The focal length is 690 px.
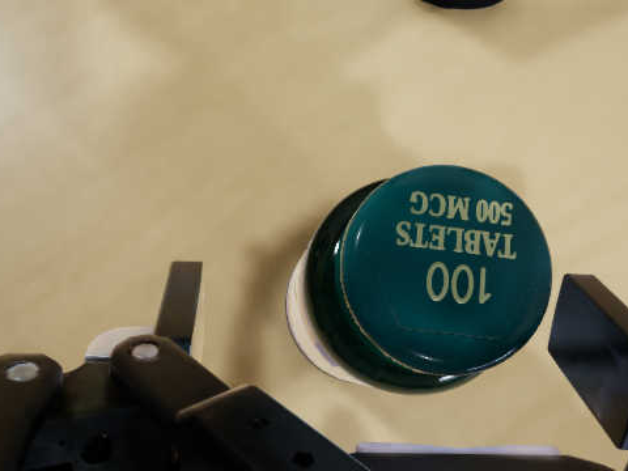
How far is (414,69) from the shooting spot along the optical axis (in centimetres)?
25.2

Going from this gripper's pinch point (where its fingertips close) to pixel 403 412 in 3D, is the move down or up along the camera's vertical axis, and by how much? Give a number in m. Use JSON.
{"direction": "down", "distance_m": 0.047}

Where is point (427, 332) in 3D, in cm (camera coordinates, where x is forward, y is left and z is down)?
(12.6, -2.0, 1.8)

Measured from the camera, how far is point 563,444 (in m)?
0.233

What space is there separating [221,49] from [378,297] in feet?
0.494

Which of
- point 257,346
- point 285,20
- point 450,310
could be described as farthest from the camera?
point 285,20

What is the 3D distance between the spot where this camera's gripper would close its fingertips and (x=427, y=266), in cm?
4.7

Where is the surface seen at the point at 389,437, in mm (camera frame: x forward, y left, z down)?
(228, -25, 67)

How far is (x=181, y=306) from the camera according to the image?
0.434 feet

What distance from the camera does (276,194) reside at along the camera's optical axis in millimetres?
239

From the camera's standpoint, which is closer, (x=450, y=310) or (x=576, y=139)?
(x=450, y=310)

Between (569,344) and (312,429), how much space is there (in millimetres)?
89

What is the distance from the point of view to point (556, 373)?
23.7 cm

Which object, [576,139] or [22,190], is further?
[576,139]

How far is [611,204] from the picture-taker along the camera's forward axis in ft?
0.819

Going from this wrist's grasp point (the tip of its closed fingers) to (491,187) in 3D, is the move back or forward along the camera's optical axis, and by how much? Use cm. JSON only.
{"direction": "back", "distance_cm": 4.2}

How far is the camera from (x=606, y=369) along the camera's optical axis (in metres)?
0.142

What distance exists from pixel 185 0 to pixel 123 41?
2.7 centimetres

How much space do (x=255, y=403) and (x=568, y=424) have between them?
173 millimetres

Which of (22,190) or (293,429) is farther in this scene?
(22,190)

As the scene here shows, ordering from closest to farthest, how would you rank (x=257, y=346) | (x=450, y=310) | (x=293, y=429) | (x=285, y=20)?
1. (x=293, y=429)
2. (x=450, y=310)
3. (x=257, y=346)
4. (x=285, y=20)

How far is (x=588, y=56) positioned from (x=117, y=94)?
0.173 m

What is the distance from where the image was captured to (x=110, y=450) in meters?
0.111

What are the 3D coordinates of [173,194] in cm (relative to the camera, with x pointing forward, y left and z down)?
(23.5, 4.9, -1.4)

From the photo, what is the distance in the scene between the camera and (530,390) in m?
0.235

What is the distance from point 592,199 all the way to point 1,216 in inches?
8.12

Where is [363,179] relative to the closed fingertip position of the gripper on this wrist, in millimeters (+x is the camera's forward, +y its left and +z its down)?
(69, -3, -31)
